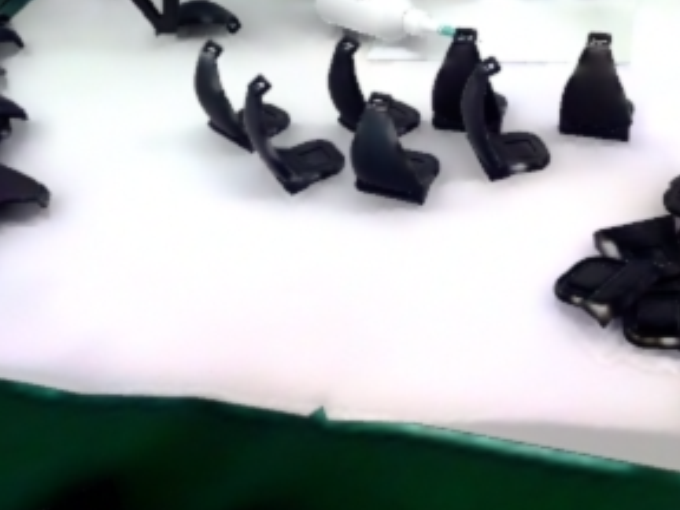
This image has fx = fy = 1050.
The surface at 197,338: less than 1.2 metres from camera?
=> Yes
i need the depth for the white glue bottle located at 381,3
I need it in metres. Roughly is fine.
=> 0.73
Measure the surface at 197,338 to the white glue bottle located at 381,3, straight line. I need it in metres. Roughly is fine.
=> 0.30
